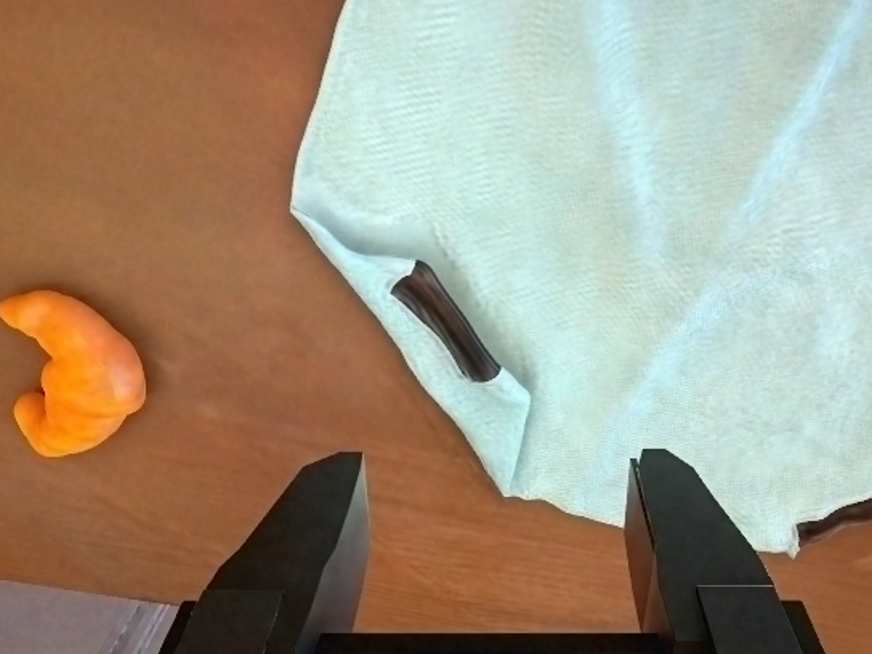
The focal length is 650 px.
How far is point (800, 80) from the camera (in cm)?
20.7
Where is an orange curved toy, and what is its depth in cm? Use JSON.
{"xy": [87, 374], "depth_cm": 22.3}
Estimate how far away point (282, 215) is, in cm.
22.8
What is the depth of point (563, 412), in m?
0.26
